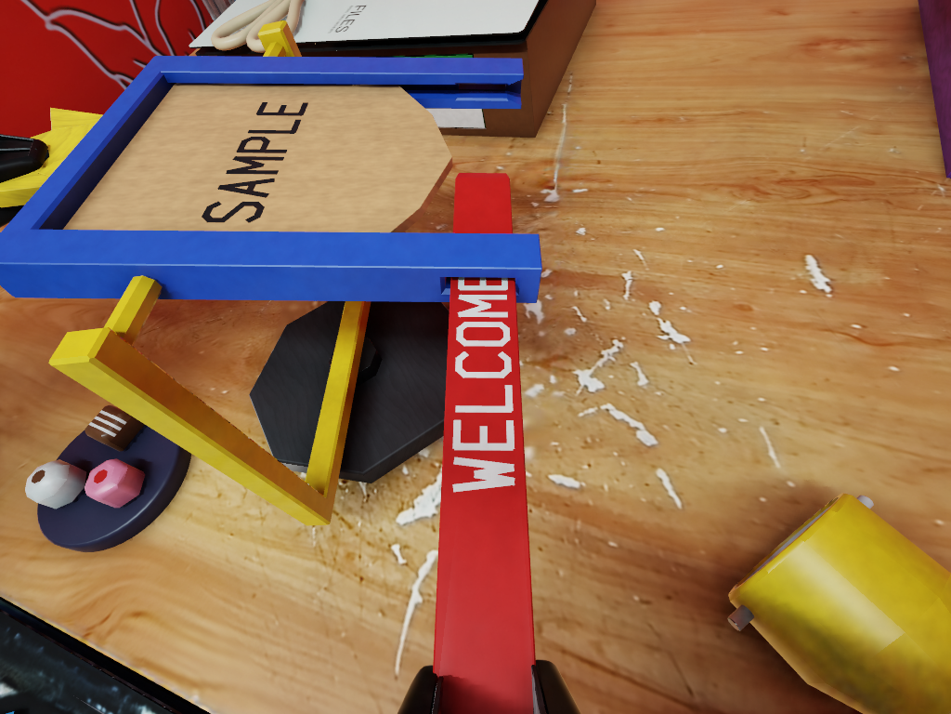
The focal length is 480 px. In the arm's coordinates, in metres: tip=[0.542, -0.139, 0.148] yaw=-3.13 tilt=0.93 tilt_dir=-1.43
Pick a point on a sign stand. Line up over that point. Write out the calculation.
Sign stand: pixel (318, 410)
Going straight down, the gripper lands at: (537, 691)
Error right in the image ~ -0.109 m
Error up in the image ~ 0.125 m
Image right, in the arm's axes = (cos(yaw), sin(yaw)) = (cos(-3.13), sin(-3.13)) = (-1.000, -0.012)
Image up, in the arm's axes = (-sin(yaw), cos(yaw)) = (0.012, -1.000)
Move = error right * image right + error up * image up = -0.109 * (-1.000, -0.012) + 0.125 * (0.012, -1.000) = (0.111, -0.124) m
New position = tip + move = (0.542, -0.139) + (0.111, -0.124) = (0.653, -0.263) m
Length of the move = sqrt(0.111**2 + (-0.124)**2) = 0.166 m
Lined up before moving (within 0.02 m)? 0.166 >= 0.02, so no
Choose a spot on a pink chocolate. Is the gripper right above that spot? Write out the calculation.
Pink chocolate: pixel (105, 481)
Going straight down, the gripper lands at: (537, 691)
Error right in the image ~ -0.210 m
Error up in the image ~ 0.087 m
Image right, in the arm's axes = (cos(yaw), sin(yaw)) = (cos(-3.13), sin(-3.13)) = (-1.000, -0.012)
Image up, in the arm's axes = (-sin(yaw), cos(yaw)) = (0.012, -1.000)
Move = error right * image right + error up * image up = -0.210 * (-1.000, -0.012) + 0.087 * (0.012, -1.000) = (0.211, -0.084) m
New position = tip + move = (0.542, -0.139) + (0.211, -0.084) = (0.753, -0.223) m
Length of the move = sqrt(0.211**2 + (-0.084)**2) = 0.227 m
Lined up (within 0.02 m)? 0.227 >= 0.02, so no
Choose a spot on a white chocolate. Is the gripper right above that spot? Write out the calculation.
White chocolate: pixel (58, 492)
Going straight down, the gripper lands at: (537, 691)
Error right in the image ~ -0.243 m
Error up in the image ~ 0.086 m
Image right, in the arm's axes = (cos(yaw), sin(yaw)) = (cos(-3.13), sin(-3.13)) = (-1.000, -0.012)
Image up, in the arm's axes = (-sin(yaw), cos(yaw)) = (0.012, -1.000)
Move = error right * image right + error up * image up = -0.243 * (-1.000, -0.012) + 0.086 * (0.012, -1.000) = (0.244, -0.083) m
New position = tip + move = (0.542, -0.139) + (0.244, -0.083) = (0.786, -0.222) m
Length of the move = sqrt(0.244**2 + (-0.083)**2) = 0.258 m
Lined up (within 0.02 m)? 0.258 >= 0.02, so no
